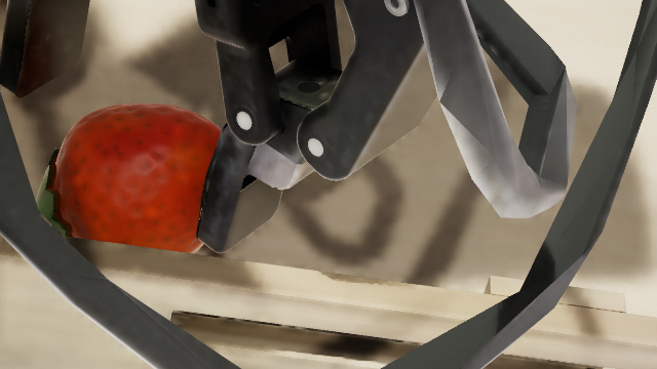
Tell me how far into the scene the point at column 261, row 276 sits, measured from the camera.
Around 486 millimetres
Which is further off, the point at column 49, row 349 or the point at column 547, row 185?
The point at column 49, row 349
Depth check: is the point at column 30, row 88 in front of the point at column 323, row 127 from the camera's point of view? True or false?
False
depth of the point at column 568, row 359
Around 496 millimetres
